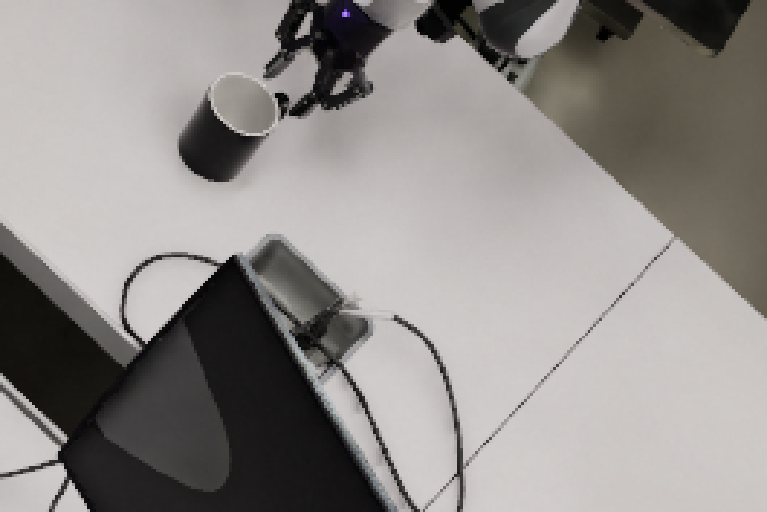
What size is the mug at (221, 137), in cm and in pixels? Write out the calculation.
Real span ≈ 12.5 cm
Edges: (197, 175), (260, 81)
Span in the image = sqrt((260 - 197)^2 + (175 - 81)^2) = 113 px
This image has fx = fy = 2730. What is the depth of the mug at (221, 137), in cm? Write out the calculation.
Depth = focal length * real span / span in the image = 2730 * 12.5 / 113 = 302.0 cm
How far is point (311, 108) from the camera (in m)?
3.005
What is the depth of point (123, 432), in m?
2.524
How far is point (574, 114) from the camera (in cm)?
434.8
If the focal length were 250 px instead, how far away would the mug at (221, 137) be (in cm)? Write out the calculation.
Depth = focal length * real span / span in the image = 250 * 12.5 / 113 = 27.7 cm
